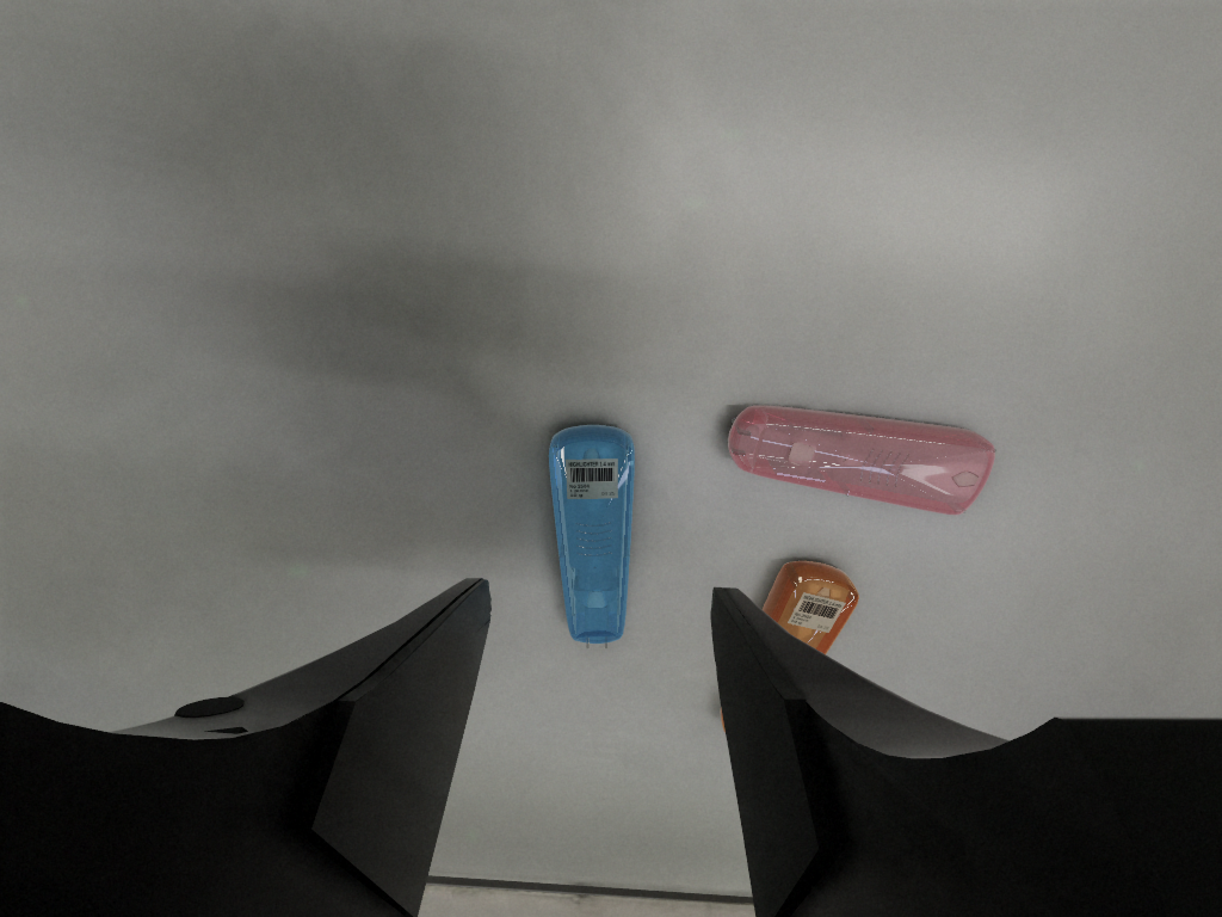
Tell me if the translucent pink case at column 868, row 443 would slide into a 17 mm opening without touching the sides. No.
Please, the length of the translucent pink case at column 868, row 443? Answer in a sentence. End to end, the translucent pink case at column 868, row 443 spans about 78 mm.
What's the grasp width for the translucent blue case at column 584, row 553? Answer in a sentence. For the translucent blue case at column 584, row 553, the width is 26 mm.
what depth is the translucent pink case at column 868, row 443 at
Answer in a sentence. Measured from the camera, the translucent pink case at column 868, row 443 is 195 mm away.
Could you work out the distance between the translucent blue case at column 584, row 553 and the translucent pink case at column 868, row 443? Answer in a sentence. Measured point to point, the translucent blue case at column 584, row 553 and the translucent pink case at column 868, row 443 are 101 mm apart.
